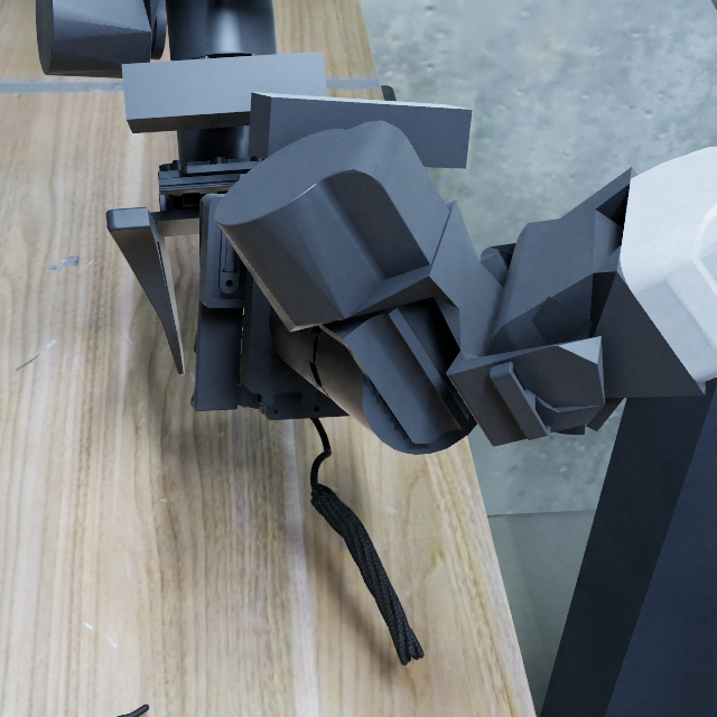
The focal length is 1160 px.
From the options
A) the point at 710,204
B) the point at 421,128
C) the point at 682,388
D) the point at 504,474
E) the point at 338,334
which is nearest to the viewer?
the point at 710,204

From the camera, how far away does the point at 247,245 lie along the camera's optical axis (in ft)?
1.33

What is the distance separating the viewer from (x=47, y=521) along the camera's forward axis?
2.169 ft

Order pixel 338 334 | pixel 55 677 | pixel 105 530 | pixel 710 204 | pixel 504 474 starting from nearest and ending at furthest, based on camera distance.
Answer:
pixel 710 204 < pixel 338 334 < pixel 55 677 < pixel 105 530 < pixel 504 474

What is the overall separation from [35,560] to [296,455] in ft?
0.54

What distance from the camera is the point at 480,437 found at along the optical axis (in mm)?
1717

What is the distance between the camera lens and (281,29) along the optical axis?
116.0 centimetres

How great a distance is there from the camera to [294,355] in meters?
0.49

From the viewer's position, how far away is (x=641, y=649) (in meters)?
1.12

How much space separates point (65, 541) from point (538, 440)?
1.17 m

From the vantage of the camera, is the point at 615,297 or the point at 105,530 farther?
the point at 105,530

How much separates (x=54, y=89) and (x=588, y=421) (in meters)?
0.78

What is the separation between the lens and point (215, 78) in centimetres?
51.9

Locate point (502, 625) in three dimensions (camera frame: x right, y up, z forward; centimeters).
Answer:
(7.7, -14.3, 62.2)

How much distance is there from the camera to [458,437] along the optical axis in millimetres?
448

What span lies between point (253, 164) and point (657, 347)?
255 millimetres

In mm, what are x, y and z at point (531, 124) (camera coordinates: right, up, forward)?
(206, 279, 1384)

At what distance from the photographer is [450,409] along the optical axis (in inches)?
16.93

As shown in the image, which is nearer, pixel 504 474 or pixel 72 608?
pixel 72 608

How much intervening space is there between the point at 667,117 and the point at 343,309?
3.580ft

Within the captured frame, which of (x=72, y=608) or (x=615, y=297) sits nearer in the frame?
(x=615, y=297)

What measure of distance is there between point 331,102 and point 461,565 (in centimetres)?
29.6

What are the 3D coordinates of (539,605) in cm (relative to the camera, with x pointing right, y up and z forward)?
(26.7, -36.5, 171.3)
